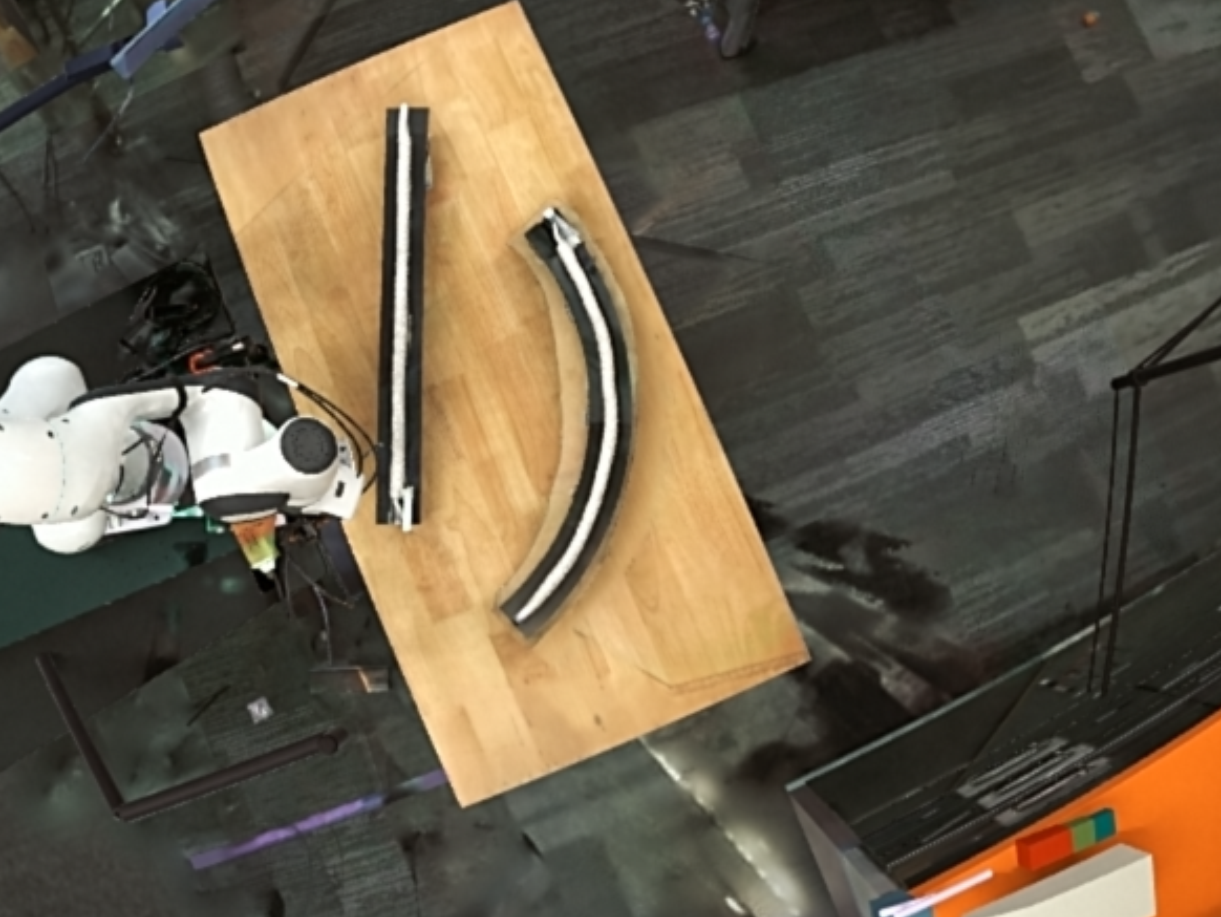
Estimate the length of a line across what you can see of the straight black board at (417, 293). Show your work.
Physical size ≈ 66.5 cm
Edges: (415, 524), (420, 107)
Size in the image = sqrt((420 - 415)^2 + (524 - 107)^2) = 417 px
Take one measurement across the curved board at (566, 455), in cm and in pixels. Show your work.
Physical size ≈ 62.3 cm
Edges: (560, 618), (577, 214)
Size in the image = sqrt((577 - 560)^2 + (618 - 214)^2) = 404 px
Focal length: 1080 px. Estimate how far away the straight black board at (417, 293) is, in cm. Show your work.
Depth = focal length * physical size / size in the image = 1080 * 66.5 / 417 = 172.2 cm
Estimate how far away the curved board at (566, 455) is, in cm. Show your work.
Depth = focal length * physical size / size in the image = 1080 * 62.3 / 404 = 166.5 cm
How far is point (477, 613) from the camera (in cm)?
165.5
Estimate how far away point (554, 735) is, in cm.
163.2
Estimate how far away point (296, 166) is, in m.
1.741
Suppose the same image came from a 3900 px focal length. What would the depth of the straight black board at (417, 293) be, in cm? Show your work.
Depth = focal length * physical size / size in the image = 3900 * 66.5 / 417 = 621.9 cm
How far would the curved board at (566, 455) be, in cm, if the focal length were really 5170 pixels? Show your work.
Depth = focal length * physical size / size in the image = 5170 * 62.3 / 404 = 797.3 cm
